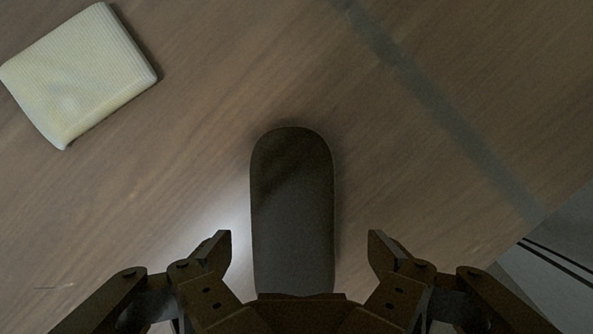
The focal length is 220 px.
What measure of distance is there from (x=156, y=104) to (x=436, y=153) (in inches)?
9.97

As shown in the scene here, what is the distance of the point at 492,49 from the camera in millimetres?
193

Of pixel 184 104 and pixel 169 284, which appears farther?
pixel 184 104

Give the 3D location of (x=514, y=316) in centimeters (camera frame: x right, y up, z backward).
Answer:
(6.5, -4.4, -6.9)

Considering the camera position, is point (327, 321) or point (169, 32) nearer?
point (327, 321)

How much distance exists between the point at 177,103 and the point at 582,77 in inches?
14.05

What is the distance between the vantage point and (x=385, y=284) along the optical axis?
75mm

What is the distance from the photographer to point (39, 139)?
0.645 ft

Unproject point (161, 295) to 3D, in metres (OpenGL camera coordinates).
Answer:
(-0.054, -0.050, -0.089)

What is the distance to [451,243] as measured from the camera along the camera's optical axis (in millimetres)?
215

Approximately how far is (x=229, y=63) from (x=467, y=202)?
25.0cm

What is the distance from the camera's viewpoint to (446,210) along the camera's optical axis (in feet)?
0.692

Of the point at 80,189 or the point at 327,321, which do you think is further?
the point at 80,189

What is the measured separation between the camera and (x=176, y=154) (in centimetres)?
20.0

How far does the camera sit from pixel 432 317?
0.092 metres

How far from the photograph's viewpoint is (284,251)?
0.175m

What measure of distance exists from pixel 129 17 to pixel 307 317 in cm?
25.3
